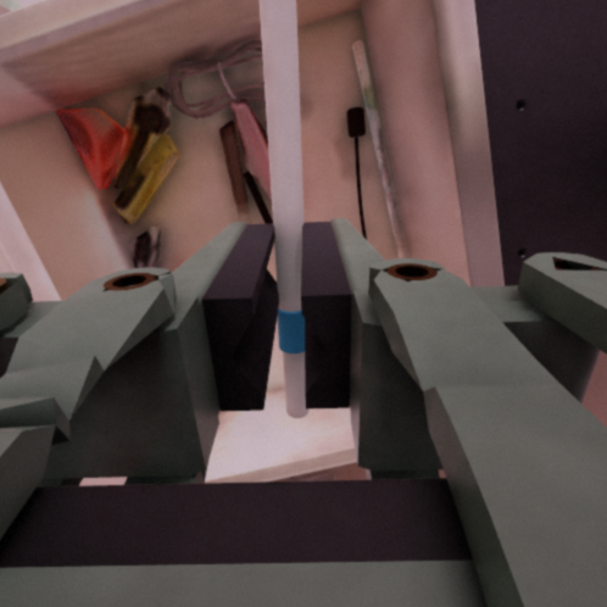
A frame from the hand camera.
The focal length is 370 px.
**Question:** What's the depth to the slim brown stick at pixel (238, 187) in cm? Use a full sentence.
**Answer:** Along the camera's viewing axis, the slim brown stick at pixel (238, 187) is 26.6 cm out.

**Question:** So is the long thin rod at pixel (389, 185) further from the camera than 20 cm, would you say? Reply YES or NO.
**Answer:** YES

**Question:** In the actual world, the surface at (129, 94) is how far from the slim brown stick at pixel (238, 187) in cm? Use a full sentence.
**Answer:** The Euclidean distance from the surface at (129, 94) to the slim brown stick at pixel (238, 187) measures 9.2 cm.

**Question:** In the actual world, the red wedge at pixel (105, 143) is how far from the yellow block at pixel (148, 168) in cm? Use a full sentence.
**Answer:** The Euclidean distance from the red wedge at pixel (105, 143) to the yellow block at pixel (148, 168) measures 3.2 cm.

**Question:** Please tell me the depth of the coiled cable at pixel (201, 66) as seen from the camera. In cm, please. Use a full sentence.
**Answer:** Judging by eye, the coiled cable at pixel (201, 66) is 23.3 cm from the camera.

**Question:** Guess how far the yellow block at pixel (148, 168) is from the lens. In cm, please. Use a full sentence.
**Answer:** The distance between the camera and the yellow block at pixel (148, 168) comes out to 25.3 cm.

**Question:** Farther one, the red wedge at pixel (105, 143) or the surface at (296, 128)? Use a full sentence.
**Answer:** Comparing the surface at (296, 128) and the red wedge at pixel (105, 143), the more distant object is the red wedge at pixel (105, 143).

